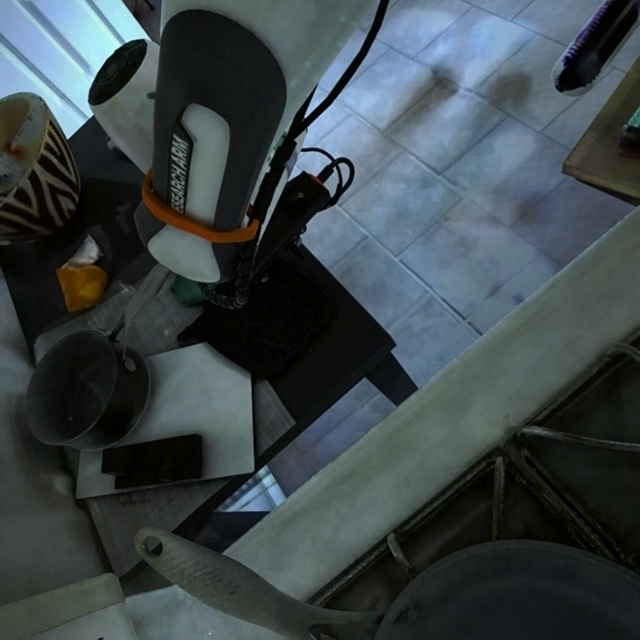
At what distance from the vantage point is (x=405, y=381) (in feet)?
2.651

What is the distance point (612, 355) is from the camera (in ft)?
1.153

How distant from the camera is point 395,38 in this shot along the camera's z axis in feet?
6.076

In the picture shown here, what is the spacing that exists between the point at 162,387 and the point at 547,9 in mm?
1843

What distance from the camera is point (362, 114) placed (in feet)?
5.810

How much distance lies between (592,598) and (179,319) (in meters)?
0.637

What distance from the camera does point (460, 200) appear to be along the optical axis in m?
1.488

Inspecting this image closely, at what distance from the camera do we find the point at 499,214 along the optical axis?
1422 mm

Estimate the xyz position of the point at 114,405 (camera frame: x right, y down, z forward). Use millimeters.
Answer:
(-281, 118, 634)

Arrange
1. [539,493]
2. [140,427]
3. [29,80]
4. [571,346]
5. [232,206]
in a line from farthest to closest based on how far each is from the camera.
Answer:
[29,80] > [140,427] > [571,346] > [539,493] > [232,206]

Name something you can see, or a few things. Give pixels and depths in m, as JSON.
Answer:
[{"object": "orange packet", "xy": [89, 291], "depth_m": 0.793}, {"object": "stove grate", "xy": [614, 352], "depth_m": 0.346}, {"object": "saucepan", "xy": [104, 385], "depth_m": 0.744}, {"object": "black rectangular block", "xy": [157, 464], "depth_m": 0.637}]

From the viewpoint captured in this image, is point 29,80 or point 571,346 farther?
point 29,80

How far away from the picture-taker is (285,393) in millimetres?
638

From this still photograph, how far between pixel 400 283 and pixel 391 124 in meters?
0.653

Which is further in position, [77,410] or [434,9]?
[434,9]

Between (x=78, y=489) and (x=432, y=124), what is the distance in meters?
1.534

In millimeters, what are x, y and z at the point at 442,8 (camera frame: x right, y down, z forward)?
(480, -1225, 1819)

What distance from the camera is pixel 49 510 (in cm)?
64.0
